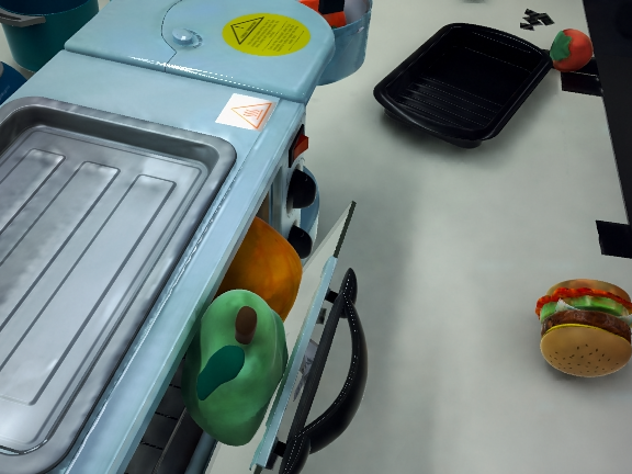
How much distance separates the camera from the toy hamburger @ (594, 323)?
521 millimeters
please estimate depth for the green toy pear @ (233, 350)
311 millimeters
From the viewpoint of this shot, is the surface at (115, 234) under 200 millimeters away? Write 1 for yes and 0 for no.
0
